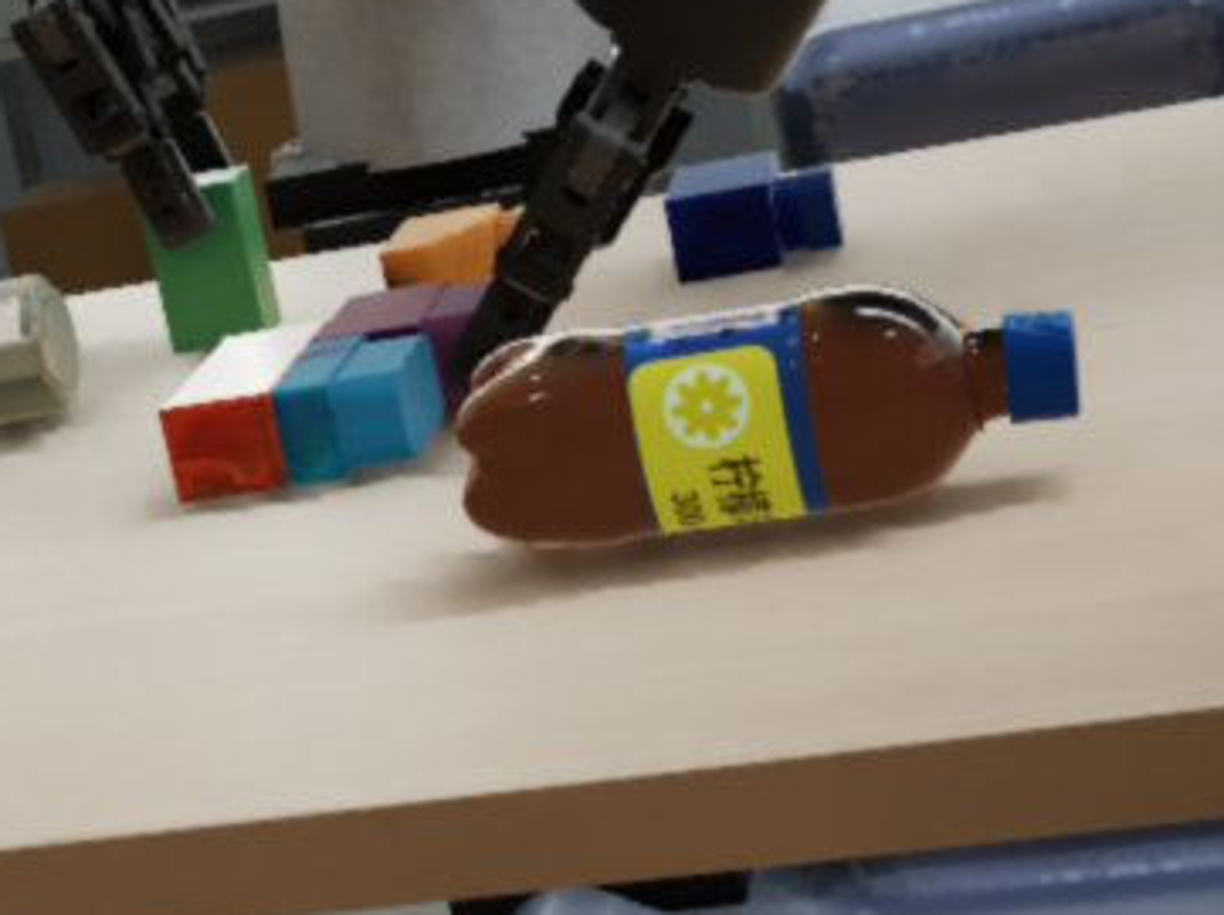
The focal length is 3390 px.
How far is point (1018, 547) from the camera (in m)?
0.844
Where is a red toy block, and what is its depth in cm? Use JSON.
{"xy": [215, 438], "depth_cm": 106.7}
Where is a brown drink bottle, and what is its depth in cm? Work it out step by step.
Pixel: (873, 384)
Edge pixels: (464, 452), (1007, 374)
Span in pixels = √((1007 - 464)² + (452 - 374)²) = 549 px
Real span ≈ 14.2 cm
Distance from the camera = focal length × real span / span in pixels = 3390 × 14.2 / 549 = 87.7 cm
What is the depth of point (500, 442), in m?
0.899
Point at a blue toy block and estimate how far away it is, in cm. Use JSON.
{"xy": [371, 421], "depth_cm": 105.2}
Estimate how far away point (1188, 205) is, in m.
1.165
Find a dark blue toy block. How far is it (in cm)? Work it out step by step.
Pixel: (740, 205)
Edge pixels: (668, 228), (837, 197)
Span in pixels = √((837 - 668)² + (228 - 197)²) = 172 px
Real span ≈ 6.0 cm
Distance from the camera = focal length × real span / span in pixels = 3390 × 6.0 / 172 = 118.3 cm
